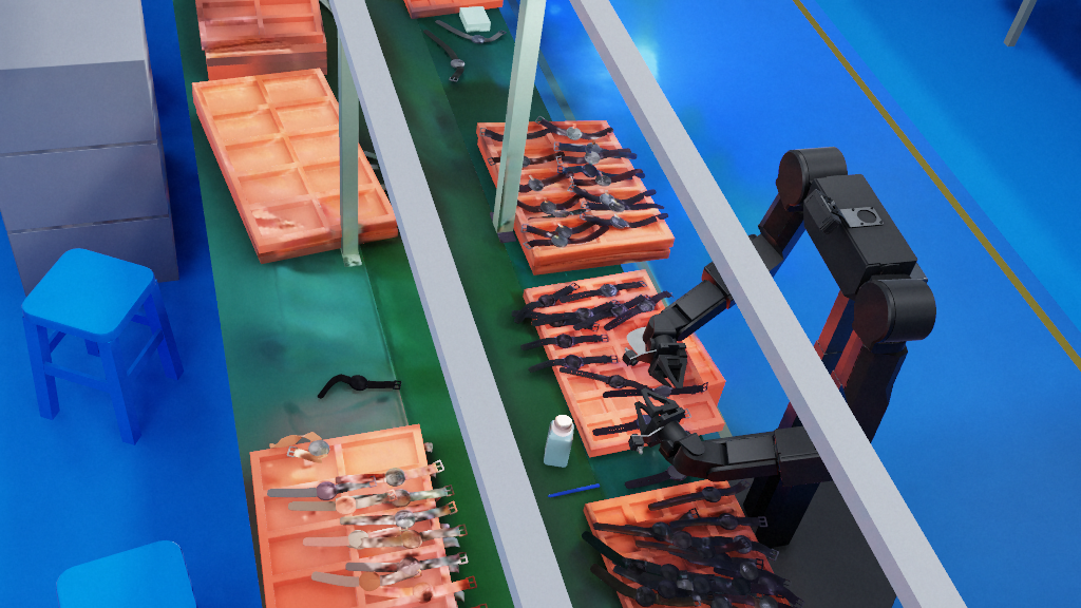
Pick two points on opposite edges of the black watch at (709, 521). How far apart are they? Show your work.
Actual size ≈ 21.6 cm
Opposite edges: (670, 521), (766, 521)
Size in pixels = 766 − 670 = 96 px
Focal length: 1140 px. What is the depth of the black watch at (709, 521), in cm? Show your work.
Distance = focal length × actual size ÷ size in pixels = 1140 × 21.6 ÷ 96 = 256.5 cm
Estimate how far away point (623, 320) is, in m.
2.911
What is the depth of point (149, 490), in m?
3.290
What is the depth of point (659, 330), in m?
2.655
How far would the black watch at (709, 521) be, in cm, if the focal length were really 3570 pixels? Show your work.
Distance = focal length × actual size ÷ size in pixels = 3570 × 21.6 ÷ 96 = 803.2 cm
